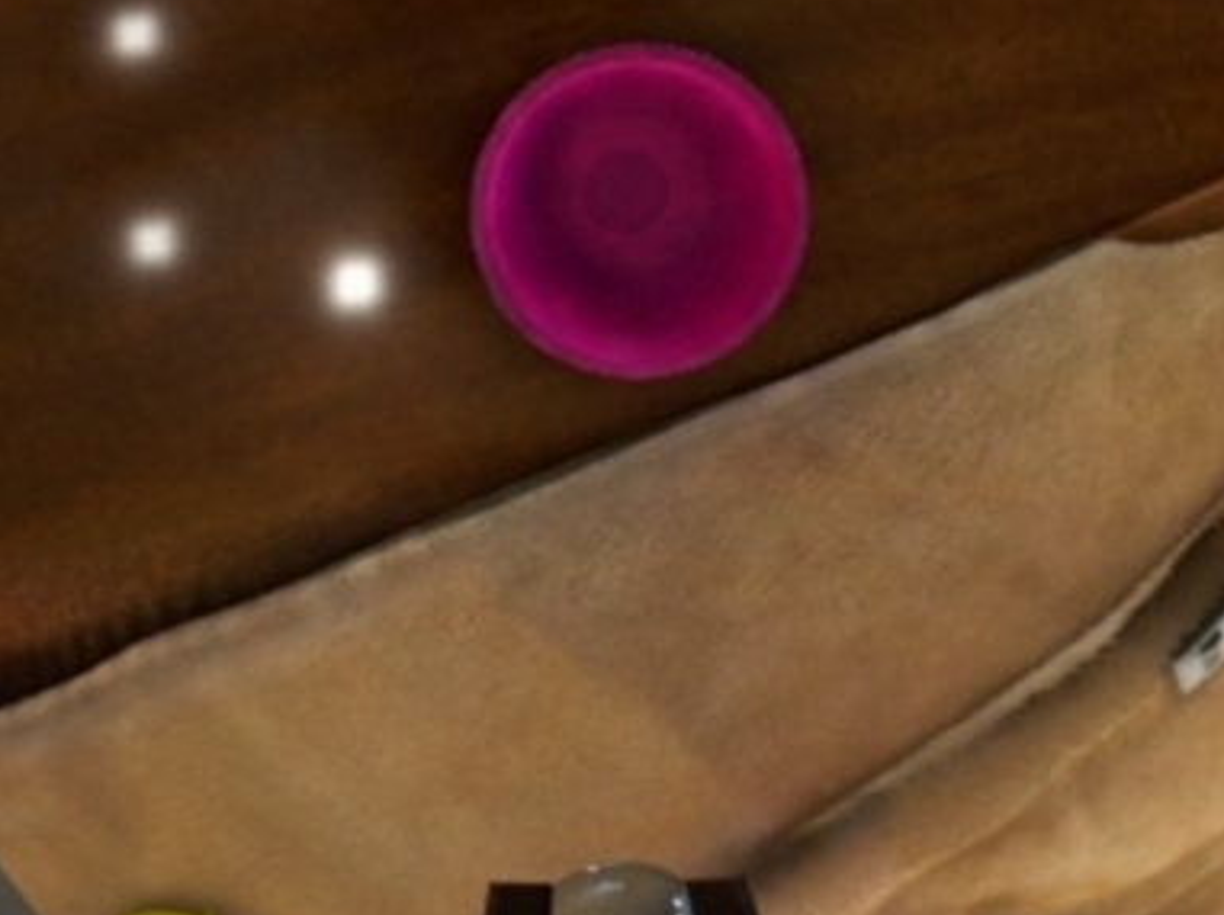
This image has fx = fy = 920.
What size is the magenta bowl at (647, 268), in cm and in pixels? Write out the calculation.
Physical span ≈ 6.0 cm
Edges: (469, 211), (809, 211)
Apparent span = 809 − 469 = 340 px
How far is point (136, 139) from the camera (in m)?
0.179
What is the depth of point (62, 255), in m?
0.187
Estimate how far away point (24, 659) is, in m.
0.228
